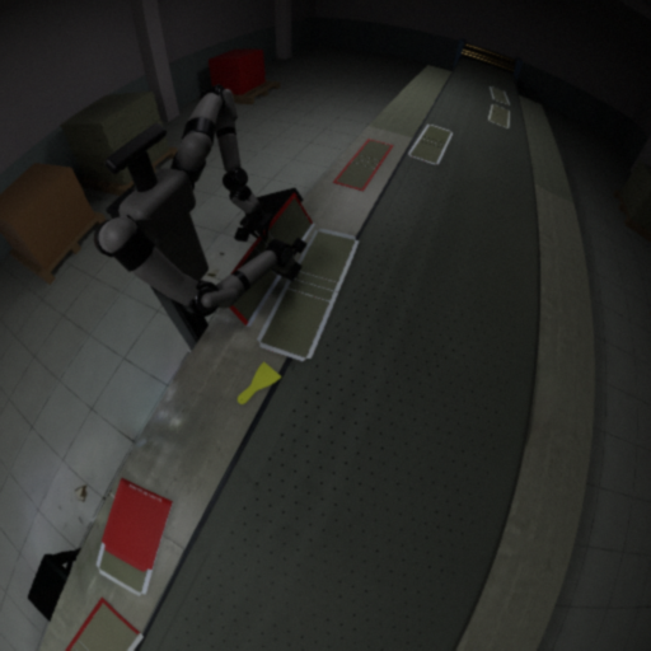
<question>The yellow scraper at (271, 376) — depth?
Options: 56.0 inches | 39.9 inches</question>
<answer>39.9 inches</answer>
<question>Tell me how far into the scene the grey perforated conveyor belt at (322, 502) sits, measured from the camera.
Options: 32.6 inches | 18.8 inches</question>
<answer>32.6 inches</answer>
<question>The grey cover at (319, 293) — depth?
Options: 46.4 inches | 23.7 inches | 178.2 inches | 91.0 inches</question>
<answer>46.4 inches</answer>
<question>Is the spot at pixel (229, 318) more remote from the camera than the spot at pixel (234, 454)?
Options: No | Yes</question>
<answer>Yes</answer>
